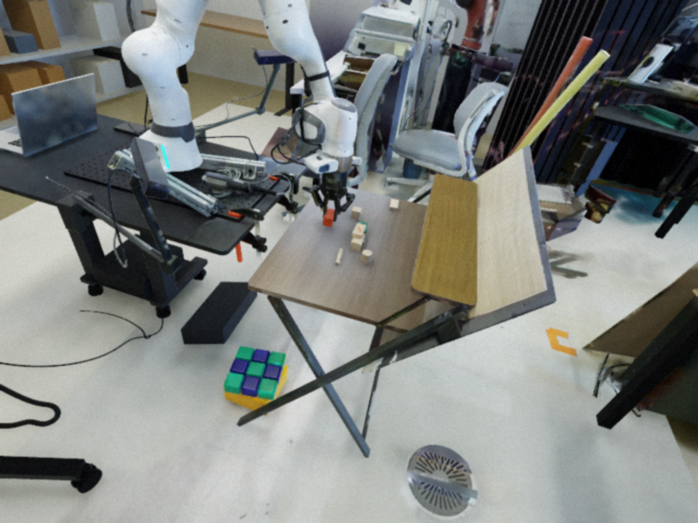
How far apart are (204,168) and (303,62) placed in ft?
1.75

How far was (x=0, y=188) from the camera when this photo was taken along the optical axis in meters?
1.15

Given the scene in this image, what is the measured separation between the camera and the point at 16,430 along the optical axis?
130.0 cm

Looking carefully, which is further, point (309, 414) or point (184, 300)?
point (184, 300)

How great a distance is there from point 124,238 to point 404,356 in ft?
6.21

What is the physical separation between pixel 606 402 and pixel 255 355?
1.51 metres

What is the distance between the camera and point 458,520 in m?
1.25

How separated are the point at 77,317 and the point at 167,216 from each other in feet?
3.11

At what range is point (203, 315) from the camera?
165.9 cm

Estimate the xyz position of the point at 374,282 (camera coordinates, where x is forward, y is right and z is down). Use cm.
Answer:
(104.0, 7.0, 5.8)

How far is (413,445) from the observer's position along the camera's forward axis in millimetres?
1424

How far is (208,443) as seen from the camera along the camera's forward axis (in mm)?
1342

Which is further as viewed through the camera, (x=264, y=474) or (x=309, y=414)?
(x=309, y=414)

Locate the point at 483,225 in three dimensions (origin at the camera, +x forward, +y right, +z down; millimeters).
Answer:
(1071, 376, -100)

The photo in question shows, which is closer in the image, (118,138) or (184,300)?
(118,138)

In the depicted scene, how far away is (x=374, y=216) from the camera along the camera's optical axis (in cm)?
130.7

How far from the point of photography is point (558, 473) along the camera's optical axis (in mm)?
1406
